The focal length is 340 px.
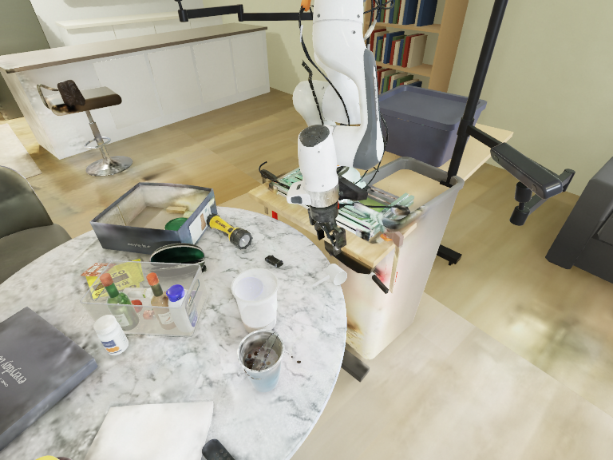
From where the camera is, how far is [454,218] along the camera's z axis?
2.48m

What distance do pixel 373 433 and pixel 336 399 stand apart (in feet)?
0.63

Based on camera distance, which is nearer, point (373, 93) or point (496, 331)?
point (373, 93)

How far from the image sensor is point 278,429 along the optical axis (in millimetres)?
694

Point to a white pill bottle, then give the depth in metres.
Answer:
[119,338], 0.814 metres

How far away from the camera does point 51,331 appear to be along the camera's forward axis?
0.85m

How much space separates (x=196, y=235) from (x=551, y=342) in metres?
1.76

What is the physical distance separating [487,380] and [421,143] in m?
1.10

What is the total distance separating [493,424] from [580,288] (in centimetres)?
109.0

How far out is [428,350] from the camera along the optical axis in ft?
5.38

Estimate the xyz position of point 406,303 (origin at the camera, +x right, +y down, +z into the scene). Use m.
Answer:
(0.456, 0.336, 1.528)

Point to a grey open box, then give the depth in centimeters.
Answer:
(114,227), 107.4 centimeters

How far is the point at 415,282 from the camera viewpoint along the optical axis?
57.35 inches

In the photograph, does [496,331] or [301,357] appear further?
[496,331]

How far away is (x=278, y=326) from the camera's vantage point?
0.90 meters

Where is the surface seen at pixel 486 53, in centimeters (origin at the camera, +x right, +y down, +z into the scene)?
(54.9, -53.6, 102.4)

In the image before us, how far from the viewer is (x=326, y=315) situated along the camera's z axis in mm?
922

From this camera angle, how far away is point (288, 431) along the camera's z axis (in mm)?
691

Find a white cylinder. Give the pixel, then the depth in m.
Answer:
(330,271), 1.005 m

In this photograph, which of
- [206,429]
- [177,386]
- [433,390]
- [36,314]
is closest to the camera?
[206,429]

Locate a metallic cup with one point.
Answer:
[272, 348]
